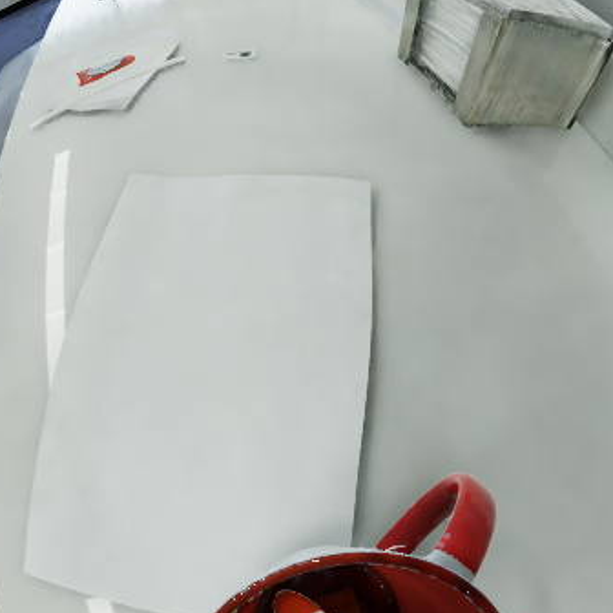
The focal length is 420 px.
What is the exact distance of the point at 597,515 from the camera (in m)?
0.179

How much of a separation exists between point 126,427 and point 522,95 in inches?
15.82

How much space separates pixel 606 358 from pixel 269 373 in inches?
8.73

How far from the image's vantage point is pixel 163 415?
208 millimetres

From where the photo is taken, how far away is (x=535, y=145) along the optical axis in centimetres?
33.5

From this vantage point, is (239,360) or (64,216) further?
(64,216)

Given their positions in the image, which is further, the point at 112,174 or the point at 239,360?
the point at 112,174

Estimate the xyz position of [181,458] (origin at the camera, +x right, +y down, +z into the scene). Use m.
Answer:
(-0.065, 0.076, 0.196)

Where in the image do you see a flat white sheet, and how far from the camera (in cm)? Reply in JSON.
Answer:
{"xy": [190, 327], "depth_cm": 23.3}

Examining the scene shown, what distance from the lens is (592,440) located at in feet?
0.662

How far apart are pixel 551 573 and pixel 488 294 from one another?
17.1 cm

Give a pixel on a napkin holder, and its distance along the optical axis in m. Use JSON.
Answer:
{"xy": [522, 66], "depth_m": 0.282}

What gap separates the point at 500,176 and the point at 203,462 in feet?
0.993

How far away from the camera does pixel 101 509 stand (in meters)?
0.180

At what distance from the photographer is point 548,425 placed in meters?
0.207

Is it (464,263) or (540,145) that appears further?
(540,145)

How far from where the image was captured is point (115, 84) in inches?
14.88

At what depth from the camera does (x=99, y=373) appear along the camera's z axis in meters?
0.218

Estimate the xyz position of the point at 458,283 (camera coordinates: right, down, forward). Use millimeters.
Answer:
(95, -17, 252)
